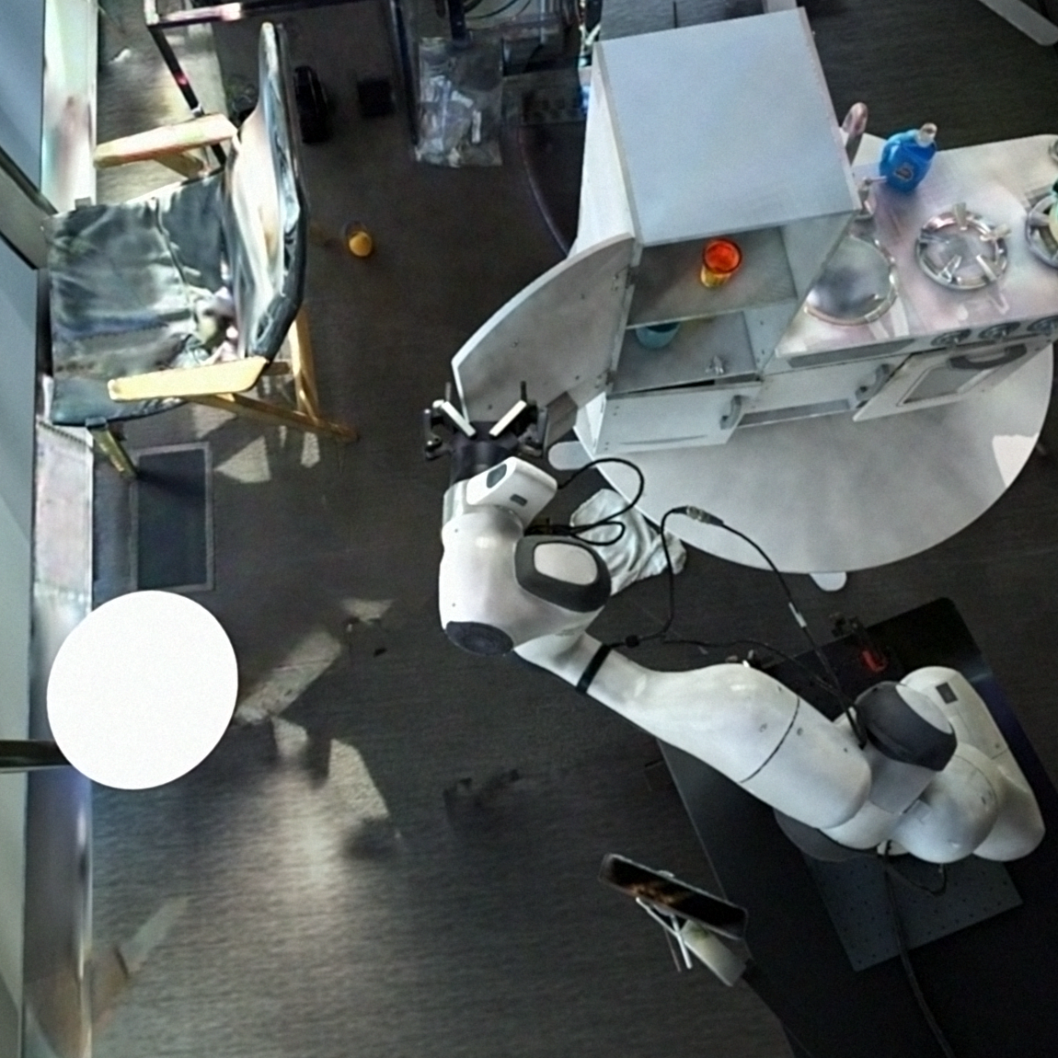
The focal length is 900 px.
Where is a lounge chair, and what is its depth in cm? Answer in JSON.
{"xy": [174, 298], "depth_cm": 234.6}
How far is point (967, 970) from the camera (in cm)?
148.9
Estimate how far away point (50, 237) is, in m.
2.410
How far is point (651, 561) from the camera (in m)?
2.481
